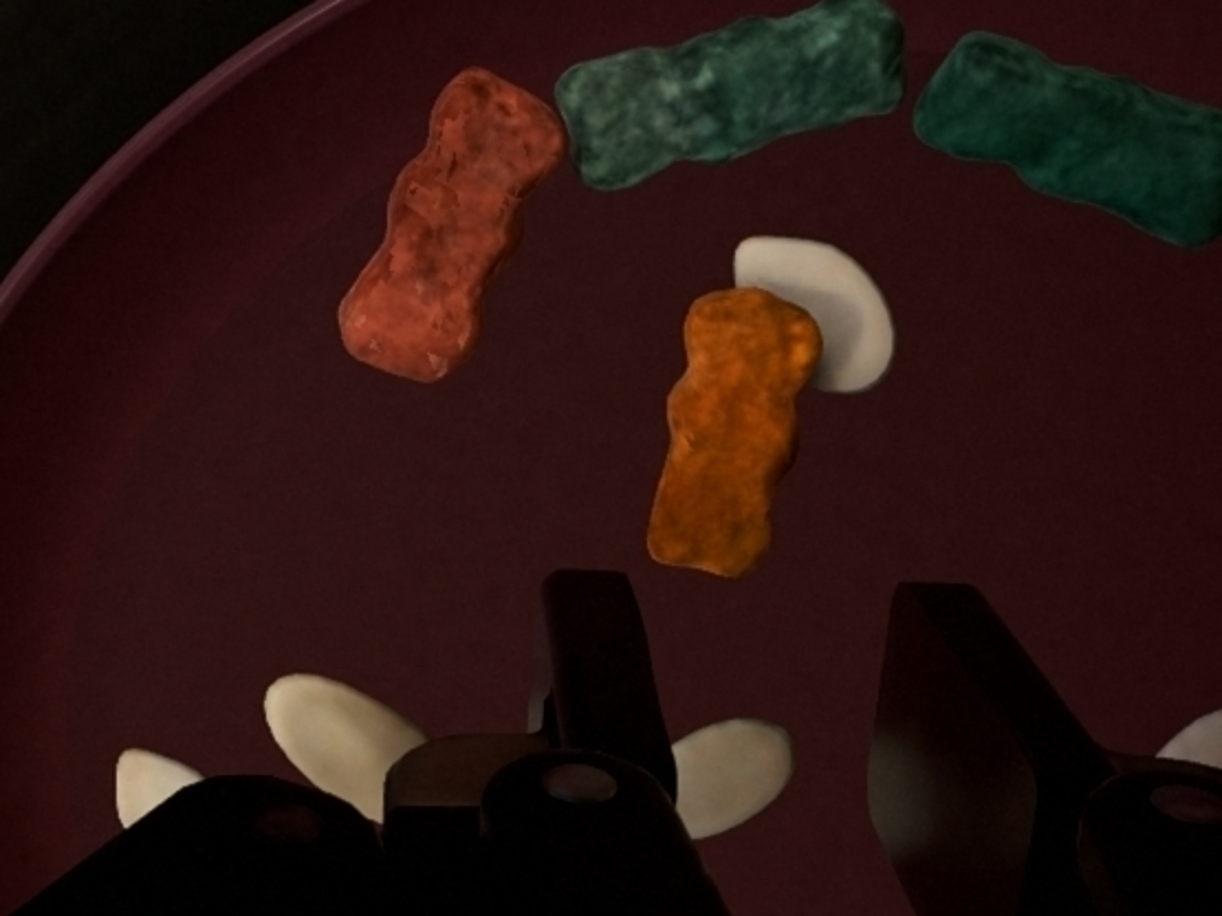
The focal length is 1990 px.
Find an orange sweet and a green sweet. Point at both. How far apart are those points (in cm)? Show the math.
Orange sweet: pixel (762, 349), depth ≈ 18.1 cm
Green sweet: pixel (800, 84), depth ≈ 17.4 cm
Difference in the image plane ≈ 2.3 cm
Depth difference = 18.1 − 17.4 = 0.7 cm
Straight-line distance = √(difference in the image plane² + depth difference²) = √(2.3² + 0.7²) = 2.4 cm
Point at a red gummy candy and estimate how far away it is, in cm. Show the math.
Location: (465, 197)
Opposite edges: (387, 372), (517, 86)
Span in the image = √((517 − 387)² + (372 − 86)²) = 314 px
Actual span ≈ 2.9 cm
Distance from the camera = focal length × actual span ÷ span in the image = 1990 × 2.9 ÷ 314 = 18.4 cm
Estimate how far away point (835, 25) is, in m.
0.172
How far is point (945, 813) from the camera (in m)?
0.150
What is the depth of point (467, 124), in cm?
17.4
